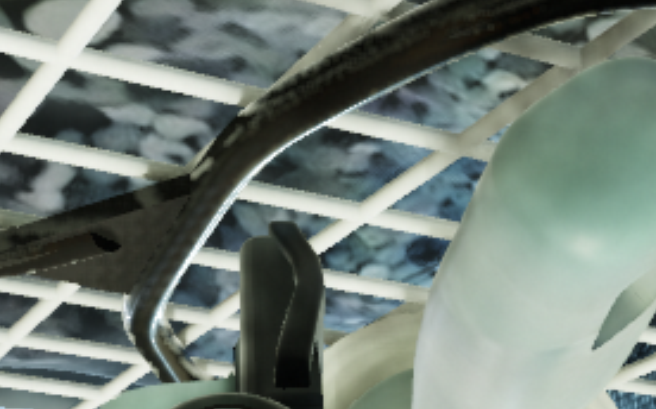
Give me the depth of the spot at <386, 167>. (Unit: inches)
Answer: 40.0in.
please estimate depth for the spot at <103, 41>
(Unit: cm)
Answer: 83.3cm.
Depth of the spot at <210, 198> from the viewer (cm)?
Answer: 21.6cm.
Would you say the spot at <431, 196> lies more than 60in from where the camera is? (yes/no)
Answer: No.
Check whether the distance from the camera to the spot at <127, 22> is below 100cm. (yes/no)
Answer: Yes.
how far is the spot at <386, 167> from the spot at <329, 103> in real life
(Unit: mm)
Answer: 826mm.
